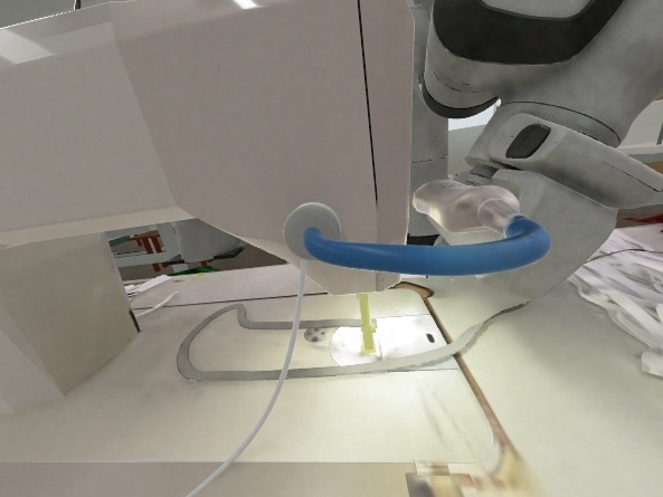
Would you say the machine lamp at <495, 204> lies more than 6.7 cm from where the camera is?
Yes
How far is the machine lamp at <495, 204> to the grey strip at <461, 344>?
14.5 cm
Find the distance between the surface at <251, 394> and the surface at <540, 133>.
26.9 cm
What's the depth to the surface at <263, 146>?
10.6 cm
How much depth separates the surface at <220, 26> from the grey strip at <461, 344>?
10.1 cm
